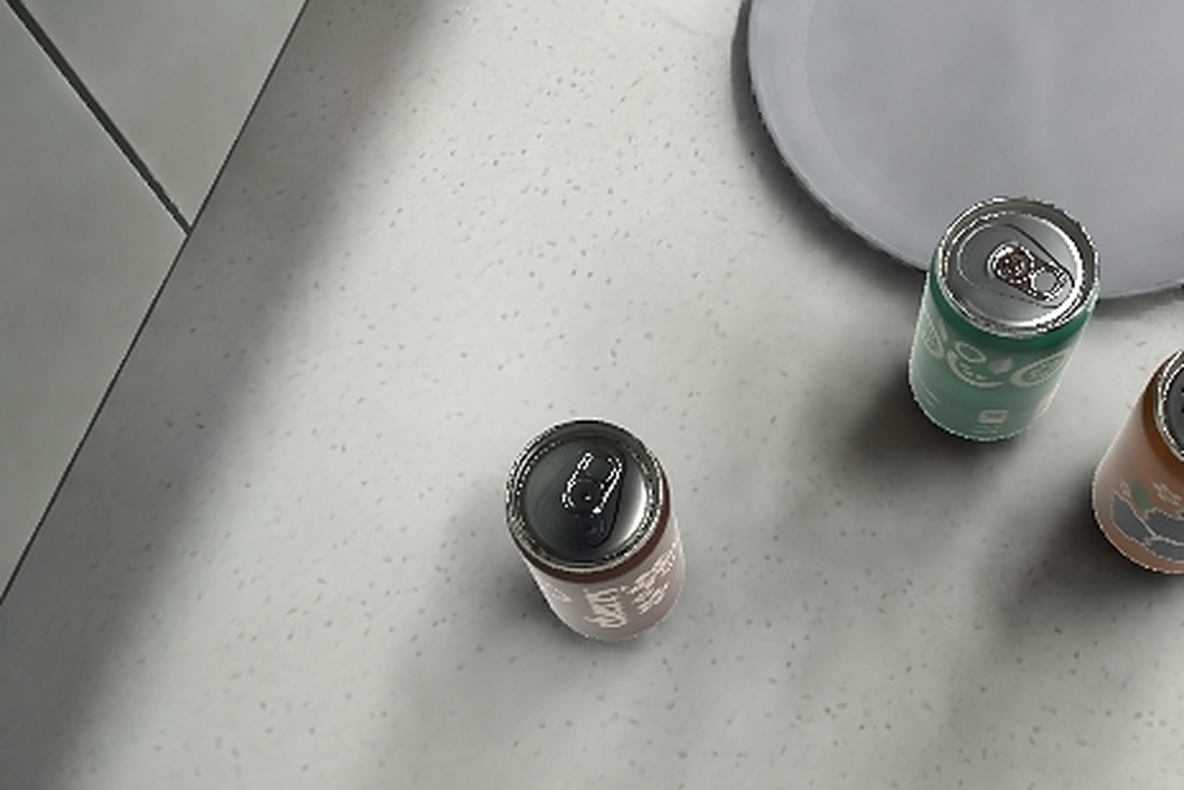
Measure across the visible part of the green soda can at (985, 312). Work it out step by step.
Actual size ~ 5.6 cm
Edge pixels: (924, 292), (1077, 343)
Size in pixels = sqrt((1077 - 924)**2 + (343 - 292)**2) = 161 px
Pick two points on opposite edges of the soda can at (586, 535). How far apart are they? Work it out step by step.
Actual size ~ 5.4 cm
Edge pixels: (528, 565), (669, 495)
Size in pixels = sqrt((669 - 528)**2 + (565 - 495)**2) = 157 px
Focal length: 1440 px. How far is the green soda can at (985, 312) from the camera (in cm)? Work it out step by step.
Depth = focal length * actual size / size in pixels = 1440 * 5.6 / 161 = 50.1 cm
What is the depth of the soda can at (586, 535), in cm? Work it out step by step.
Depth = focal length * actual size / size in pixels = 1440 * 5.4 / 157 = 49.5 cm
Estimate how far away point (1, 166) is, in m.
0.540
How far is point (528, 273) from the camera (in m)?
0.646
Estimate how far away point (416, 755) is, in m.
0.569
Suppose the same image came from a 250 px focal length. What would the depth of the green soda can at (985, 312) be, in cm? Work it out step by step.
Depth = focal length * actual size / size in pixels = 250 * 5.6 / 161 = 8.7 cm
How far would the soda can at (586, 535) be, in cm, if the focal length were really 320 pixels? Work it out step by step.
Depth = focal length * actual size / size in pixels = 320 * 5.4 / 157 = 11.0 cm
